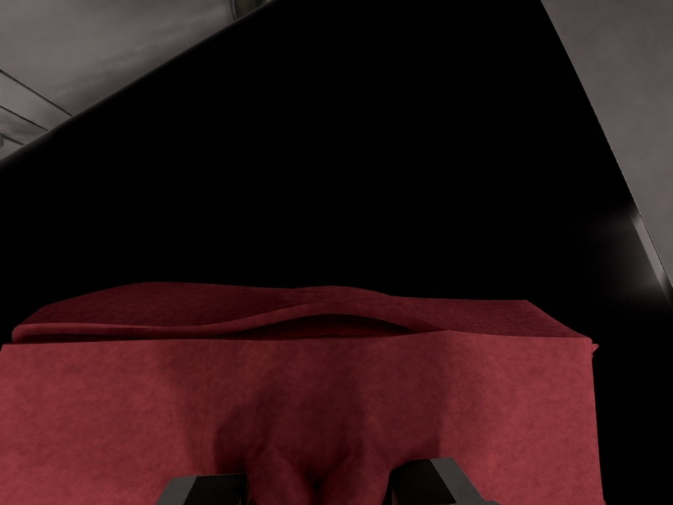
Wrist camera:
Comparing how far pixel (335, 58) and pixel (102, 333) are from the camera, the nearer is pixel (102, 333).
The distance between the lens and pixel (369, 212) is 230 mm.
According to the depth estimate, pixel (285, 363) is 85 mm from the camera.
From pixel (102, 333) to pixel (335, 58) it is 189 mm.
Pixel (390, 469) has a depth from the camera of 72 mm.
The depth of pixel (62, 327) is 101 mm.
